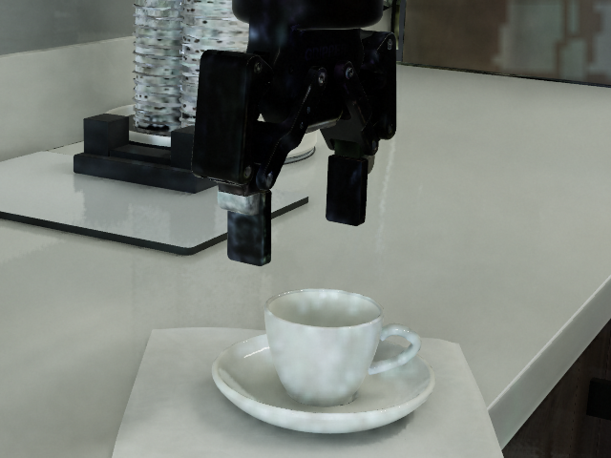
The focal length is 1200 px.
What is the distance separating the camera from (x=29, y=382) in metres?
0.655

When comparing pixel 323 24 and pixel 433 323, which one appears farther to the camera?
pixel 433 323

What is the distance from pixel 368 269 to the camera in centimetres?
87.8

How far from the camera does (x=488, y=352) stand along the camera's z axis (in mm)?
728

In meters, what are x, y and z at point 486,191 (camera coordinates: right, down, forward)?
(0.171, -0.036, 1.130)

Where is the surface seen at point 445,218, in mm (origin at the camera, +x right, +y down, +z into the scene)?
(120, -9, 1029)

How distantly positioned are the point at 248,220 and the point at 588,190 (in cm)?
65.1

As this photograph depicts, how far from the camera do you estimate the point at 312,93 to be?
574mm

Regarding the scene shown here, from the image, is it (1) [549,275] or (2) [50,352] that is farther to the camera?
(1) [549,275]

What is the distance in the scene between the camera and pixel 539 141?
1.375 metres

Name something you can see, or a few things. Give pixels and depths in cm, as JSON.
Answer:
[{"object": "white board", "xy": [61, 190], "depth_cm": 103.8}, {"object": "white cup", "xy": [305, 343], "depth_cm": 60.0}]

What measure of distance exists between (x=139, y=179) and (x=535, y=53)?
0.958 m

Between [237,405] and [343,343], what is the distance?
0.063 meters

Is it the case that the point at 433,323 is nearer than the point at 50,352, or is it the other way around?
the point at 50,352

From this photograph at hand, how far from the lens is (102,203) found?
100.1 cm

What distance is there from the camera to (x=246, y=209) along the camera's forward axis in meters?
0.560

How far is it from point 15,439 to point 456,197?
23.59 inches

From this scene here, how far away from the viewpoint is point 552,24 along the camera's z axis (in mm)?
1828
